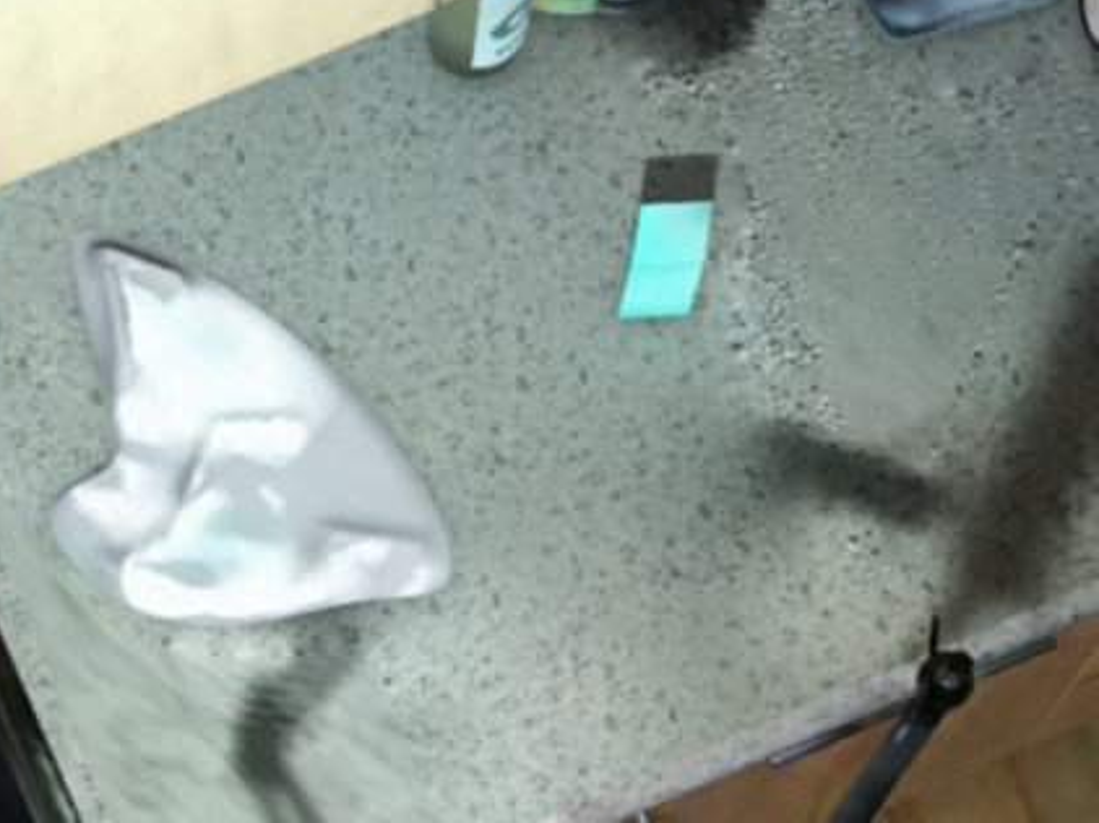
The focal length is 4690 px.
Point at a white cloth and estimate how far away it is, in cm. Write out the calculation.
Location: (212, 498)
Edge pixels: (240, 624), (270, 317)
Size in the image = sqrt((270 - 240)^2 + (624 - 317)^2) = 308 px
Real size ≈ 19.9 cm
Distance from the camera = focal length * real size / size in the image = 4690 * 19.9 / 308 = 303.0 cm
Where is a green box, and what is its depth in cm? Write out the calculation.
Location: (667, 259)
Edge pixels: (627, 253), (703, 264)
Size in the image = sqrt((703 - 627)^2 + (264 - 253)^2) = 77 px
Real size ≈ 4.8 cm
Distance from the camera = focal length * real size / size in the image = 4690 * 4.8 / 77 = 292.4 cm
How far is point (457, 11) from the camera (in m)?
2.898
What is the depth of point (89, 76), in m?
2.273
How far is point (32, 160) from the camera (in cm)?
234.8
